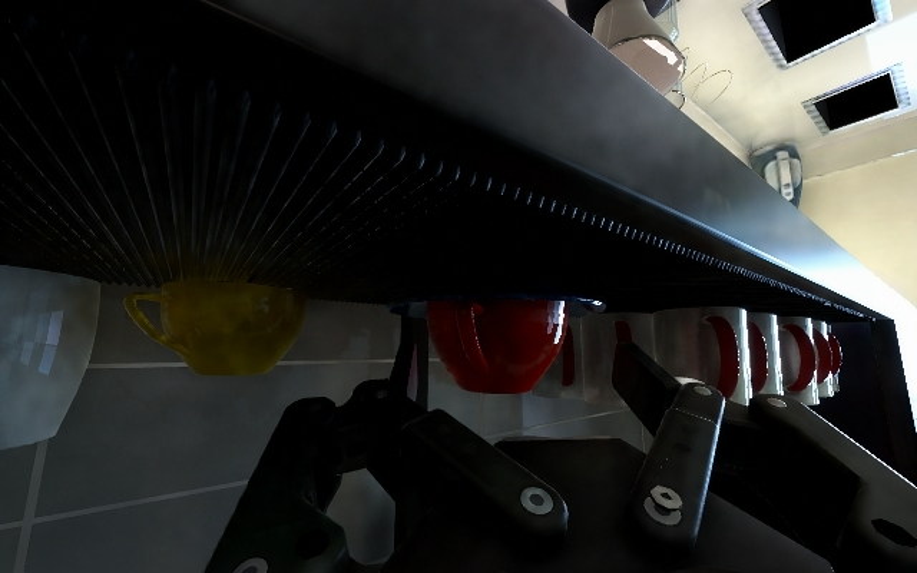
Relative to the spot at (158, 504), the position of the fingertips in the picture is higher.
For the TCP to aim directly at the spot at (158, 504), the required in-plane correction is 26.2 centimetres to the left and 17.2 centimetres down.
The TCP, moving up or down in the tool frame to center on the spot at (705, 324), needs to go 5.8 centimetres down.
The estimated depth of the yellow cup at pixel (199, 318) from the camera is 22.9 centimetres.
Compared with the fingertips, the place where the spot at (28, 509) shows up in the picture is lower.
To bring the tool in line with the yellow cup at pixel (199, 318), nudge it left.
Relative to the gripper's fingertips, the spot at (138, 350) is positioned 28.2 centimetres to the left, 5.6 centimetres down and 12.1 centimetres forward.
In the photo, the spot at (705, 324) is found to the right of the gripper.
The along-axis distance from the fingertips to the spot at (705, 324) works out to 16.8 centimetres.
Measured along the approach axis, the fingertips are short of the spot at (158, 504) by 8.2 centimetres.
